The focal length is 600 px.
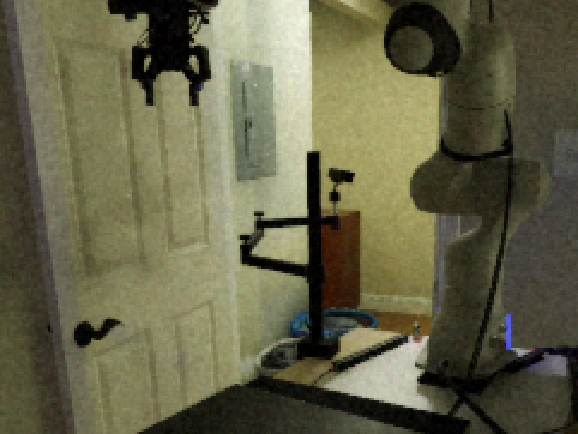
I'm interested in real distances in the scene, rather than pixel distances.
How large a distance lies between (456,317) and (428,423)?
38.5 centimetres

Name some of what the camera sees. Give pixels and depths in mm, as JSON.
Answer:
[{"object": "light switch plate", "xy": [572, 140], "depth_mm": 1713}]

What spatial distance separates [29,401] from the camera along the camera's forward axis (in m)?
1.57

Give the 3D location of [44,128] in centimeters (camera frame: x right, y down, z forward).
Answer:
(-57.1, -19.7, 147.6)

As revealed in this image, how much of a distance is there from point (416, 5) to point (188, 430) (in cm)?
68.5

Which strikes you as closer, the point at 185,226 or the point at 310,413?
the point at 310,413

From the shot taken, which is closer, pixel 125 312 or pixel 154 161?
pixel 125 312

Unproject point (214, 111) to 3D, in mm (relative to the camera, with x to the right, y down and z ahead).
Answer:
(-251, -343, 2139)

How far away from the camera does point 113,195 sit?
1.69m

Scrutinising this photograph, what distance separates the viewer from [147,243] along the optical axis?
1813mm

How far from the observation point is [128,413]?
1729mm

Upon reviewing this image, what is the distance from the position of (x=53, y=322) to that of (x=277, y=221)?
64.4 centimetres

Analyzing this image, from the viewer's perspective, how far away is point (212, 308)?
214.3cm

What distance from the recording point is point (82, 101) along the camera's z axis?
1.59m

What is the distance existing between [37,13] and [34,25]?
0.03m

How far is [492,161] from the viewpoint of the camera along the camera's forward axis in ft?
3.72

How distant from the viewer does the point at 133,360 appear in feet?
5.74

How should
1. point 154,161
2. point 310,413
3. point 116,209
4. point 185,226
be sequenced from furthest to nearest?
point 185,226 → point 154,161 → point 116,209 → point 310,413
